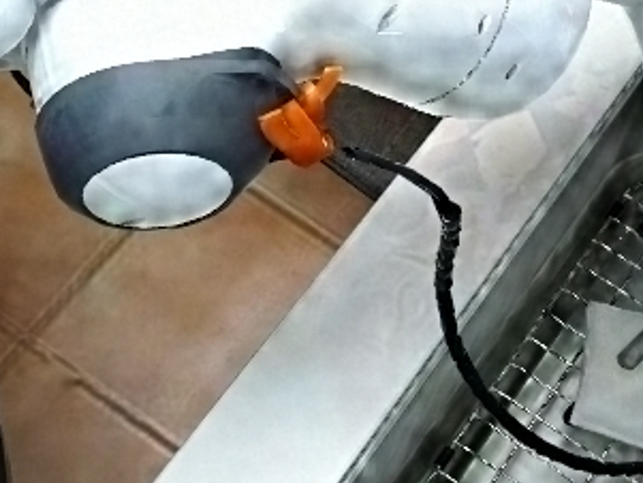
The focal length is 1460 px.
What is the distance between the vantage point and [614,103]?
3.321 feet

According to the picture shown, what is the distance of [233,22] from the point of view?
0.661 m

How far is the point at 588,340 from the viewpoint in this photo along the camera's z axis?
3.757 feet

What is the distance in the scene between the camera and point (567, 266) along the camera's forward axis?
121.6 cm

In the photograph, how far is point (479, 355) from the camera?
1.140 meters

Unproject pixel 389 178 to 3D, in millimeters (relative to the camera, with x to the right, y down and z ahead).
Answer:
(95, -87, 2010)

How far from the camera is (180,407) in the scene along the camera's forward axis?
73.01 inches

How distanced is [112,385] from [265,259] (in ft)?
0.861

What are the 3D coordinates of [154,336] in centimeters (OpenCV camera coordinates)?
(-21.4, 12.2, 189.4)

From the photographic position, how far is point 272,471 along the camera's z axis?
87.9 cm

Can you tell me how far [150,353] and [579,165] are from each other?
0.979 m

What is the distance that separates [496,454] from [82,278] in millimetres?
902

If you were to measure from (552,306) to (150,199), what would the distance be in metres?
0.592

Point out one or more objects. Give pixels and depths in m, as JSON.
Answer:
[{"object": "white sponge", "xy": [603, 404], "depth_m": 1.122}]

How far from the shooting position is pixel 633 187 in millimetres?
1233
